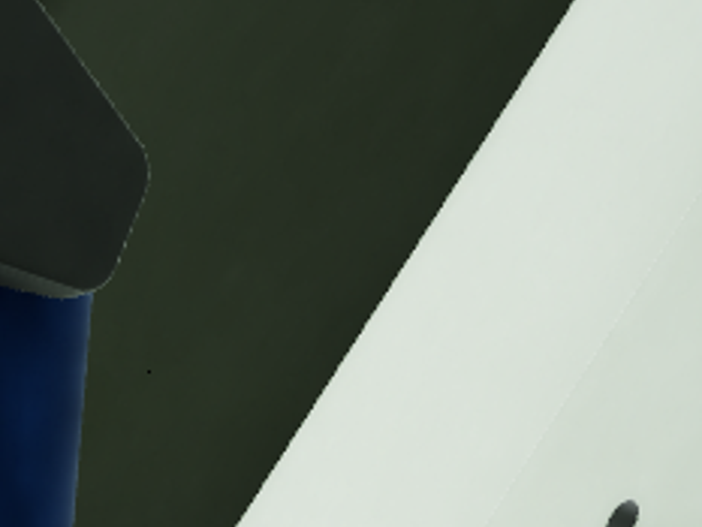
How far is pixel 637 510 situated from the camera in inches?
22.96

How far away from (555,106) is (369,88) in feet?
0.140

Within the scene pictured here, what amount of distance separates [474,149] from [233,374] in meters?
0.032

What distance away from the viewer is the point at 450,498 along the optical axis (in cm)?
62.0

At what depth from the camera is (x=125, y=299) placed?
693 millimetres

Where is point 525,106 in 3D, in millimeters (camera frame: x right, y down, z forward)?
(14, -13, 639)

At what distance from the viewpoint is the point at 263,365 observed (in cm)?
66.7

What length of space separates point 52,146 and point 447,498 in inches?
4.30

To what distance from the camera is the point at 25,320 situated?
53.3 centimetres

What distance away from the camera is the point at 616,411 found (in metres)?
0.589

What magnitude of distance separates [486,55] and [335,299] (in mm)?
24

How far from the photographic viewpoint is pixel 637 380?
0.589 meters

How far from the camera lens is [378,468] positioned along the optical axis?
63.1cm

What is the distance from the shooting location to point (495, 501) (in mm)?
615

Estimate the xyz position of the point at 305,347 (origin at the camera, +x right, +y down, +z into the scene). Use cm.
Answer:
(-0.4, 0.7, 66.3)

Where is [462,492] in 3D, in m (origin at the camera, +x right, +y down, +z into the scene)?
(0.009, 0.018, 0.619)
